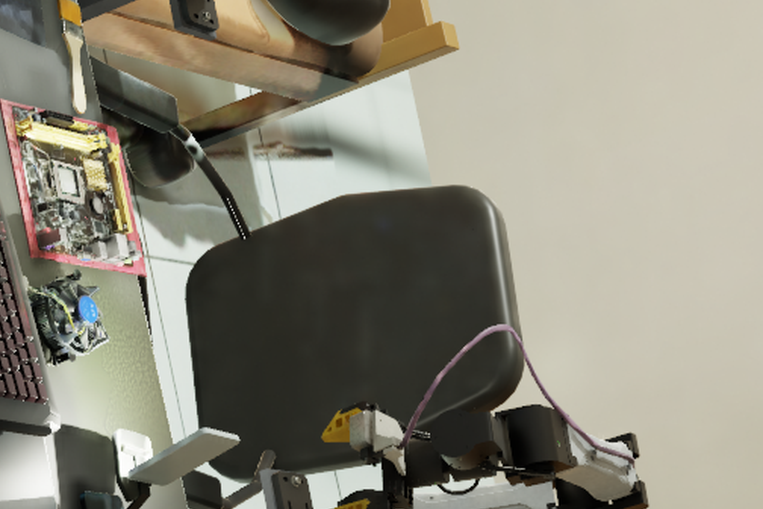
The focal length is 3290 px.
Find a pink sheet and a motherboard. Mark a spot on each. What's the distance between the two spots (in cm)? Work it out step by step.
Pink sheet: at (21, 188), depth ≈ 379.6 cm
Motherboard: at (61, 212), depth ≈ 384.1 cm
Gap in the image plane ≈ 4.8 cm
Depth gap = 384.1 - 379.6 = 4.5 cm
Total distance = √(gap in the image plane² + depth gap²) = √(4.8² + 4.5²) = 6.6 cm
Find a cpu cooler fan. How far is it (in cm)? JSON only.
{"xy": [67, 302], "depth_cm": 372.7}
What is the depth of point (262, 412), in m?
4.496
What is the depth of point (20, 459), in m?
3.598
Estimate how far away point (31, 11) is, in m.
3.926
